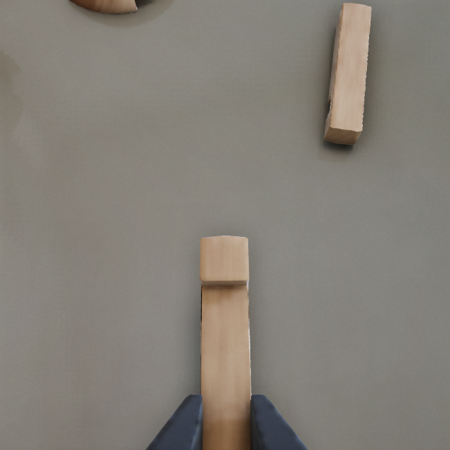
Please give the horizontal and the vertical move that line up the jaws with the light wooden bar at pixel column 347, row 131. Right 42 mm, up 51 mm
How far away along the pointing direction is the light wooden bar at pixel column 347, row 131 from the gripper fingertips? 80 mm
